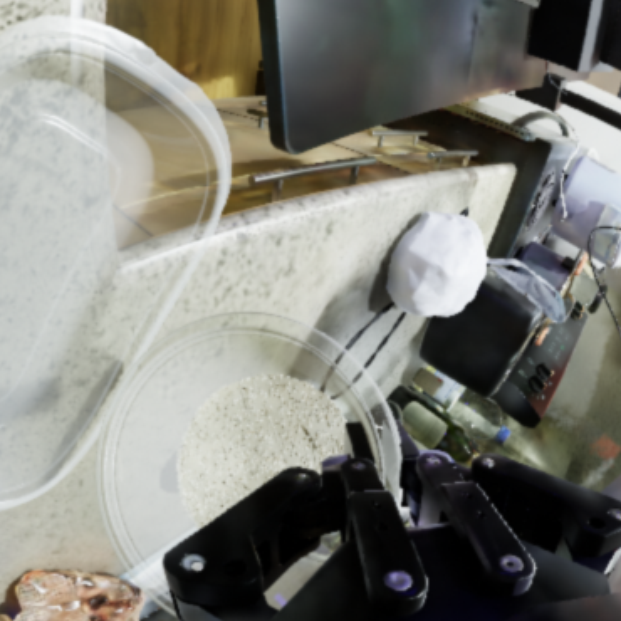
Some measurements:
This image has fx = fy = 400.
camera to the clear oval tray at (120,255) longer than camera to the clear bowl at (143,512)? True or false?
True
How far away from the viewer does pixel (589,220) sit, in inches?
34.2 inches.
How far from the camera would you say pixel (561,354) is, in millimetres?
Roughly 1077 millimetres.
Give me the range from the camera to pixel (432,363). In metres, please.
Depth: 0.799 metres.
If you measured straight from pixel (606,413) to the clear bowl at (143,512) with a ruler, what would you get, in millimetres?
Around 1440 millimetres.
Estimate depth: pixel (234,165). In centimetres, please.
Approximately 49.6 centimetres.
